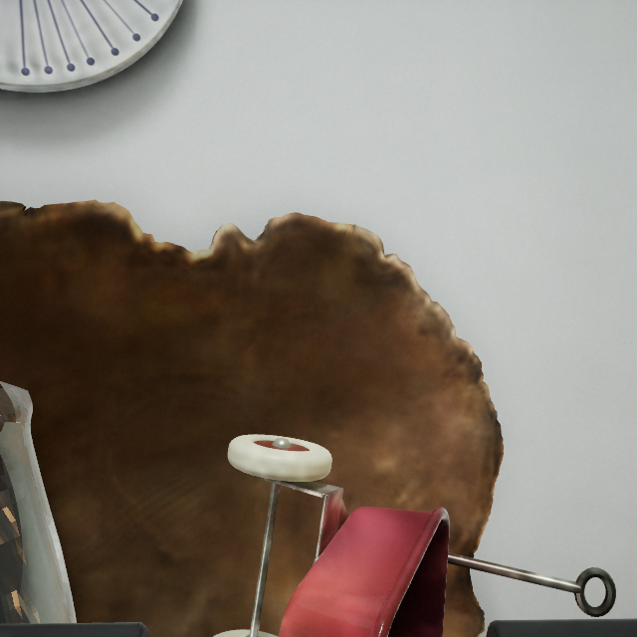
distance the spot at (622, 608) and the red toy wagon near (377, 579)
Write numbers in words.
twenty-four centimetres
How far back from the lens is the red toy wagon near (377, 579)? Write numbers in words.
ten centimetres
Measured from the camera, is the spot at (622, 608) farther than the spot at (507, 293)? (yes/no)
yes
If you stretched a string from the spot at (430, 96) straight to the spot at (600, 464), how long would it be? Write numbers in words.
seventeen centimetres
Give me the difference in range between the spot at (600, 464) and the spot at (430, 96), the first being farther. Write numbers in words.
four centimetres
